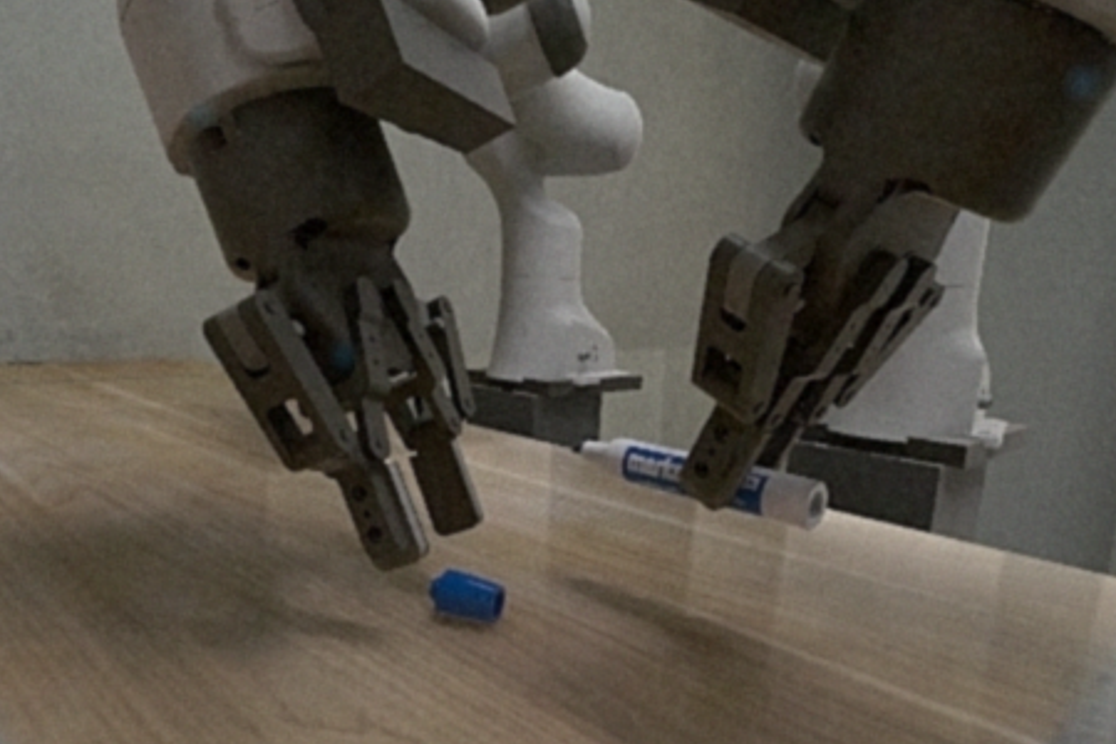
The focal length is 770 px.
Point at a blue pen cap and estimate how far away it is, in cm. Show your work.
Pixel: (472, 603)
Edges: (431, 587), (503, 605)
Apparent size = √((503 - 431)² + (605 - 587)²) = 74 px
Actual size ≈ 3.0 cm
Distance = focal length × actual size / apparent size = 770 × 3.0 / 74 = 31.2 cm
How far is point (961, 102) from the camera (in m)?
0.20
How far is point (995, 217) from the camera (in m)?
0.22
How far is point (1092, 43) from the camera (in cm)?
19.1
